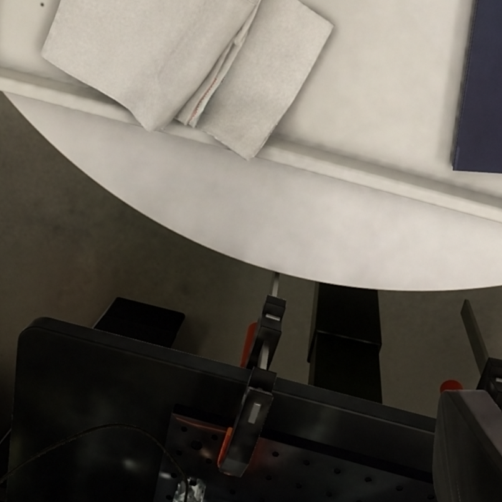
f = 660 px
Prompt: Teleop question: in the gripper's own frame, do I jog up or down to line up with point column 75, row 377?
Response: down

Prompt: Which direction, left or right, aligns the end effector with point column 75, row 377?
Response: left

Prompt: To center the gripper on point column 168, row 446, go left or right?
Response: left

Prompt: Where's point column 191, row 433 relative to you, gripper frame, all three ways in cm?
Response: 3.4 to the left, then 22.2 down, then 36.0 forward

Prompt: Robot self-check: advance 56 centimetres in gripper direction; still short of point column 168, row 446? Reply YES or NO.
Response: NO

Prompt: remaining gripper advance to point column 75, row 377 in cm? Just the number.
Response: 38.2

